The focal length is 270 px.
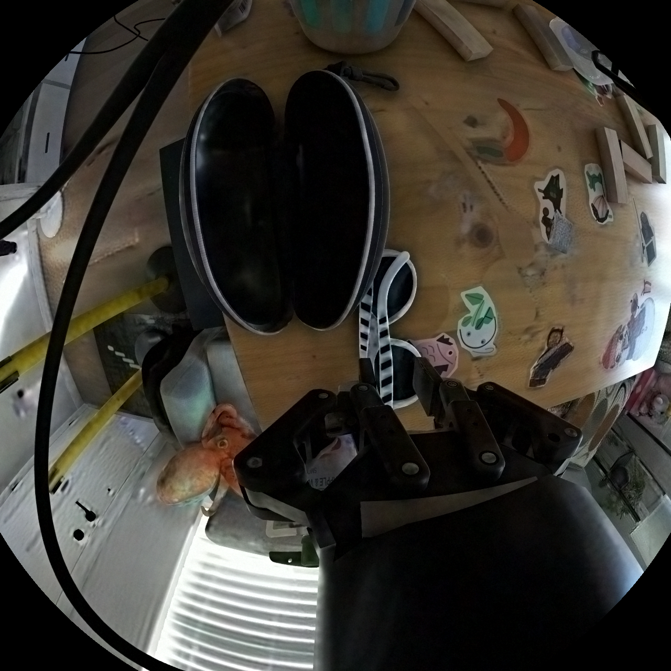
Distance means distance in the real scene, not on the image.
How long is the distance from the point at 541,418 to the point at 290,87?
243 millimetres

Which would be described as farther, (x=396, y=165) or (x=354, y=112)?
(x=396, y=165)

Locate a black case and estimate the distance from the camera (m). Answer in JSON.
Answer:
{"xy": [276, 225], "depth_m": 0.166}

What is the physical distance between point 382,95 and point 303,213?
10.6 cm

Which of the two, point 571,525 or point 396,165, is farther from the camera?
point 396,165

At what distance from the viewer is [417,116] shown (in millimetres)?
136

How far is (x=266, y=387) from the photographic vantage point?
22.5 centimetres

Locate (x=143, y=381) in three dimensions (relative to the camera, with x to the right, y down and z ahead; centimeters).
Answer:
(-71.5, 17.1, 81.3)

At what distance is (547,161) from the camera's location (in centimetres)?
13.7

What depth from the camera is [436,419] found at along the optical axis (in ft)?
0.413

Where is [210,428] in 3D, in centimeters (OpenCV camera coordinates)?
(-44.7, 33.1, 84.8)

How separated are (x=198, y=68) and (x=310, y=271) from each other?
0.200m

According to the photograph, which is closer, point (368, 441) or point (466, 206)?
point (368, 441)

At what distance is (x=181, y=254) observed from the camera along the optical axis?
692mm

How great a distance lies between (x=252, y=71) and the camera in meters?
0.121

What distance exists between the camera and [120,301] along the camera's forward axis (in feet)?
2.546

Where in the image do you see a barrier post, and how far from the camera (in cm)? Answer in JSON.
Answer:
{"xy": [123, 392], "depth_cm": 97.5}

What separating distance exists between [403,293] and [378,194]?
0.297 ft

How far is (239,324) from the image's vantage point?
0.452 ft
